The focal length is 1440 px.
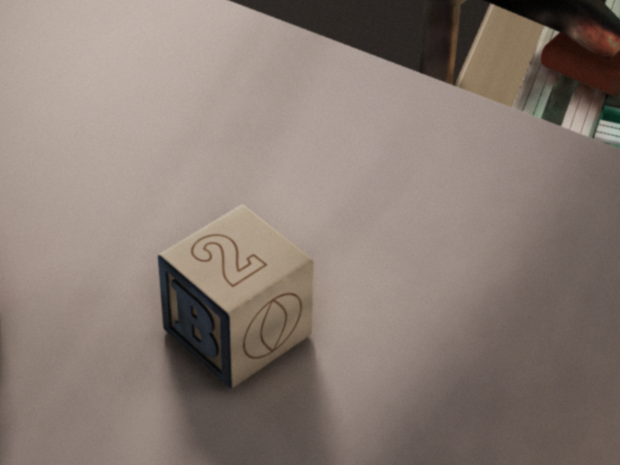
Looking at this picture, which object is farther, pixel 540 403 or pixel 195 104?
pixel 195 104

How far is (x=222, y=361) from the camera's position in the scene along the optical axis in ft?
1.26

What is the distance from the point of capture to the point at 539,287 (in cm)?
42.2

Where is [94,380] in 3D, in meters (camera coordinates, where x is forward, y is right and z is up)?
(0.393, -0.059, -0.040)

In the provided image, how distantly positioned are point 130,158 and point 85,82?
4.3cm

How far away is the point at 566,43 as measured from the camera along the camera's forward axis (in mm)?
640

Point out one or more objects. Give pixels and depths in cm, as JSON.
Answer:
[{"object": "wooden block", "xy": [212, 275], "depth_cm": 38.0}]

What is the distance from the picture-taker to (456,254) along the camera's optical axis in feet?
1.41

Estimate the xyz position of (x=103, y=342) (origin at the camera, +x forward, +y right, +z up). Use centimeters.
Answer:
(40.3, -5.8, -3.1)

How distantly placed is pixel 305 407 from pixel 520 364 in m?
0.06

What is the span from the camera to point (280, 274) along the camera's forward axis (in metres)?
0.38

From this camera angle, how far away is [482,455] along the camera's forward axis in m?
0.38

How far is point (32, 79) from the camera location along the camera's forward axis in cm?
48.8

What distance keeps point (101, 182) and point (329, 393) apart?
0.362 feet

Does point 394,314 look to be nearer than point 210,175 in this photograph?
Yes

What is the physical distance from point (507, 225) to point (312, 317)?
7.6 cm

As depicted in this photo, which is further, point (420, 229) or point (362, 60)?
point (362, 60)

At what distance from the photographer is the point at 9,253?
428 millimetres
